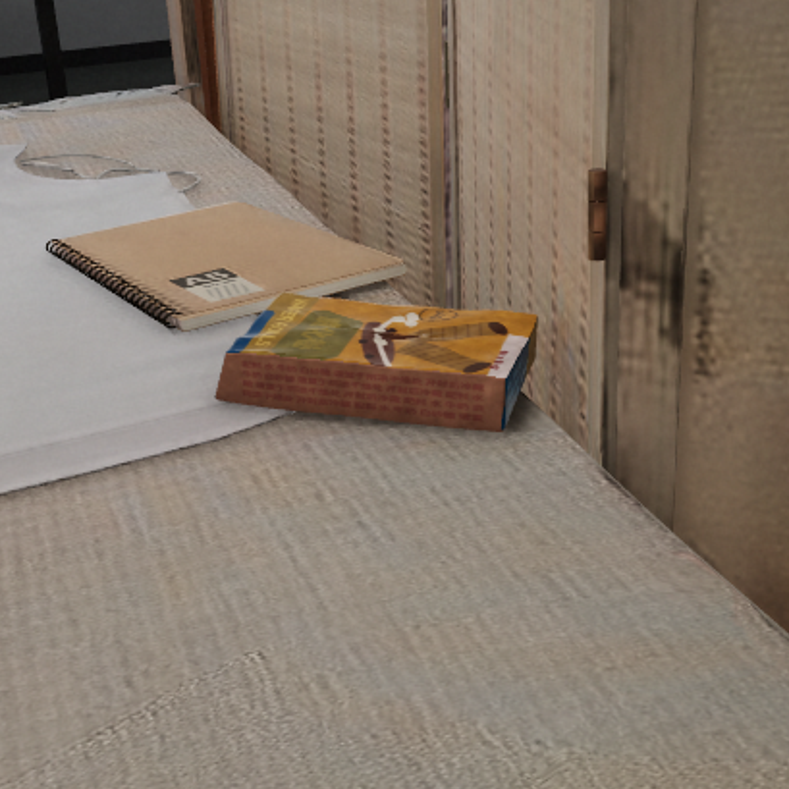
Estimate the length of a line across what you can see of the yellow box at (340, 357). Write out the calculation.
True size ~ 14.7 cm
Opposite edges: (229, 348), (528, 373)
Size in pixels = sqrt((528 - 229)**2 + (373 - 348)**2) = 300 px
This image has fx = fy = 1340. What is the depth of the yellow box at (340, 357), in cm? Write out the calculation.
Depth = focal length * true size / size in pixels = 1340 * 14.7 / 300 = 65.7 cm
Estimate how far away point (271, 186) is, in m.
1.07
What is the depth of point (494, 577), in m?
0.51
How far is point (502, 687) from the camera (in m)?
0.45
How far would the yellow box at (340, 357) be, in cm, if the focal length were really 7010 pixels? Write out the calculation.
Depth = focal length * true size / size in pixels = 7010 * 14.7 / 300 = 343.5 cm
